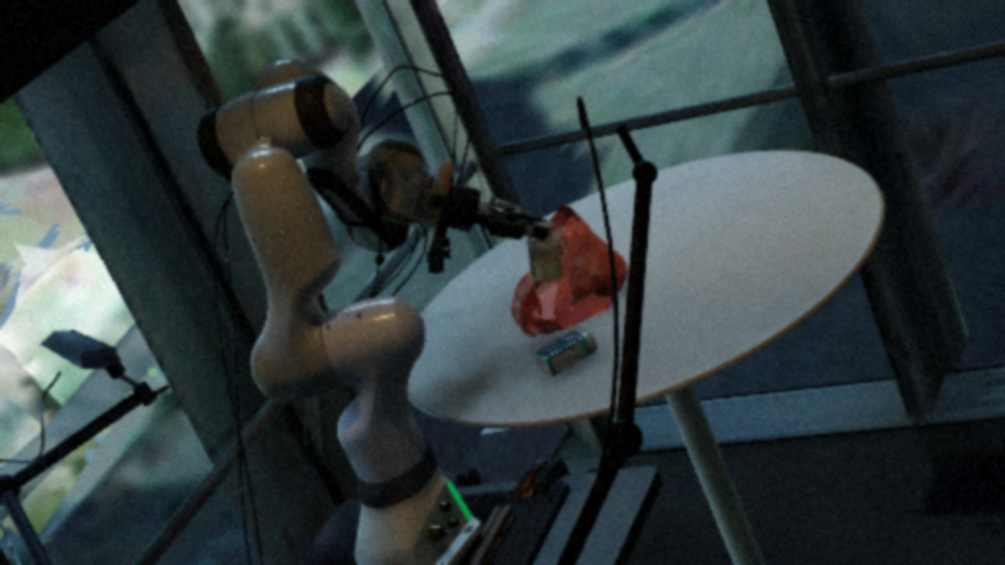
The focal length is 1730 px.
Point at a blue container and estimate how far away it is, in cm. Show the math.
Location: (568, 344)
Edges: (540, 366), (592, 336)
Apparent span = √((592 - 540)² + (366 - 336)²) = 60 px
Real span ≈ 10.1 cm
Depth = focal length · real span / apparent span = 1730 · 10.1 / 60 = 291.2 cm
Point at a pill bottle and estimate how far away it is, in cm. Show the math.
Location: (542, 259)
Edges: (542, 239), (548, 282)
Apparent span = √((548 - 542)² + (282 - 239)²) = 43 px
Real span ≈ 7.5 cm
Depth = focal length · real span / apparent span = 1730 · 7.5 / 43 = 301.7 cm
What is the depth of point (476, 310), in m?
3.219
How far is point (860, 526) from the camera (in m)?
3.977
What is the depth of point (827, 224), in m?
2.958
